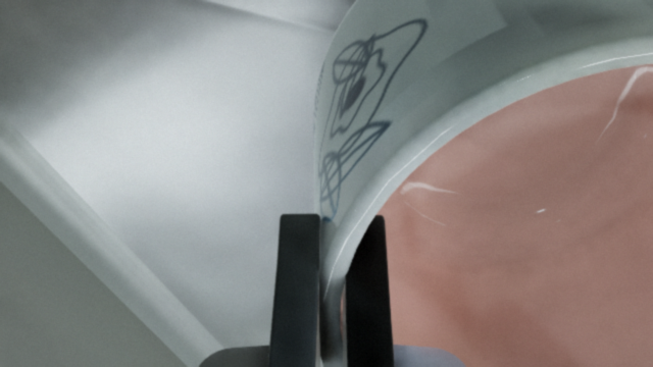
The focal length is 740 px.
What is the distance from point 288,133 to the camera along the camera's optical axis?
233 mm

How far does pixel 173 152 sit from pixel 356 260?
12.6 centimetres

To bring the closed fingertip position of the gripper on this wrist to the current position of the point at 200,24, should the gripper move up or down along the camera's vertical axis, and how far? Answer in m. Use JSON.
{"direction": "up", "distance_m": 0.057}

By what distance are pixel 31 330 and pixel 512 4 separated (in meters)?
0.161

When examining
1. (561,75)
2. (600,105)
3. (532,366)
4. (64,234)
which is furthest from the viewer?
(64,234)

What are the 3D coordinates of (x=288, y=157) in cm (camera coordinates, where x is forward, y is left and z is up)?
(23.7, 1.2, 0.8)

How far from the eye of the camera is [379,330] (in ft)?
0.369

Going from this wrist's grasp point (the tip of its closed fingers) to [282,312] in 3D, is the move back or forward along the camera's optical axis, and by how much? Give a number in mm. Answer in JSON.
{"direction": "back", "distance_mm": 23}

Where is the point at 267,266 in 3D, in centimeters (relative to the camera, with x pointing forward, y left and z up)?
(26.1, 2.1, -2.9)

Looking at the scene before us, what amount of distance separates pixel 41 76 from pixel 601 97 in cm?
16.0

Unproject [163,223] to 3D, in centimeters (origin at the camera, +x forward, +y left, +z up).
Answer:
(24.9, 5.5, -1.4)

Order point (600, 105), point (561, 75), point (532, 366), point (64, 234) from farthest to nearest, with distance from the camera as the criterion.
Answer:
1. point (64, 234)
2. point (600, 105)
3. point (532, 366)
4. point (561, 75)

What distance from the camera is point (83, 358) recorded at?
0.223 metres

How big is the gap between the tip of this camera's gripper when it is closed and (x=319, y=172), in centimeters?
1.6

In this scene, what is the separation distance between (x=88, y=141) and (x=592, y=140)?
5.93 inches

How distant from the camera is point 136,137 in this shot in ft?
0.756

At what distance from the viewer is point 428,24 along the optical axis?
131 millimetres

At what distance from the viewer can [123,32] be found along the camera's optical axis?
0.695 ft

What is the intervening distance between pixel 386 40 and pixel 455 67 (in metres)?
0.030

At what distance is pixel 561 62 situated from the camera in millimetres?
100

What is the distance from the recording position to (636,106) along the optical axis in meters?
0.200

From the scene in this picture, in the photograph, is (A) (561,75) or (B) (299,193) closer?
(A) (561,75)

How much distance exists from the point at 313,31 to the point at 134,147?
6.8 cm

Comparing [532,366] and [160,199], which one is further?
[160,199]

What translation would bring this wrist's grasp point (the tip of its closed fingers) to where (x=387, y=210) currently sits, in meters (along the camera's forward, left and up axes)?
(0.073, -0.016, 0.004)

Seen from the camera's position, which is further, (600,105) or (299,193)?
(299,193)

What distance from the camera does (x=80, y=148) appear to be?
0.232m
